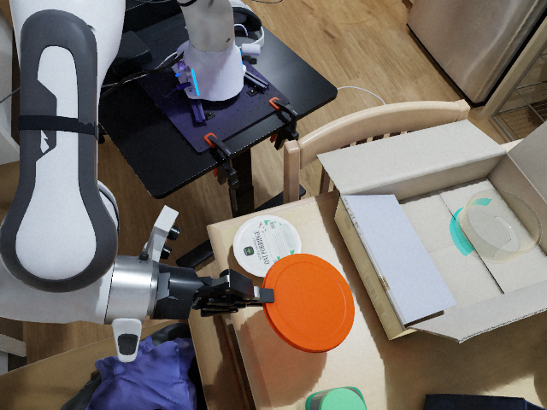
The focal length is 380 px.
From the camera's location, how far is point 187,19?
2.744 feet

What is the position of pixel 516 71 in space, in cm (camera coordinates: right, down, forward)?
(117.2, -64.5, 181.6)

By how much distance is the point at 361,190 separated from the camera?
30.37 inches

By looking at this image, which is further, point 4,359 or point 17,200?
point 4,359

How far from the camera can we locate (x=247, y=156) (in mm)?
1189

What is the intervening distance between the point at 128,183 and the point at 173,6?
875 mm

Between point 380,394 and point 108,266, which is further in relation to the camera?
point 380,394

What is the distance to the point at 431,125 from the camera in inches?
36.44

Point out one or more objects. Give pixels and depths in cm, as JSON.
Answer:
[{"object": "orange round disc", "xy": [321, 289], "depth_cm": 60.9}, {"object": "clear container", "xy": [501, 237], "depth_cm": 81.0}]

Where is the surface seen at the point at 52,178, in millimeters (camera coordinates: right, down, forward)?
(-196, -23, 334)

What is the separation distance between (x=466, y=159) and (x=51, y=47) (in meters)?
0.778

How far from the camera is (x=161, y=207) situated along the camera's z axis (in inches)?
68.34

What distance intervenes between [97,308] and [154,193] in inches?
19.52

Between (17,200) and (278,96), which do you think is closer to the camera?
(17,200)

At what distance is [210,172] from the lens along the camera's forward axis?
1841 mm

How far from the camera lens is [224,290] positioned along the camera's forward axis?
49.0cm

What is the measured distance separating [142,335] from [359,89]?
175.1 centimetres

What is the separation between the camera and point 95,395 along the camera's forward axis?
2.752ft
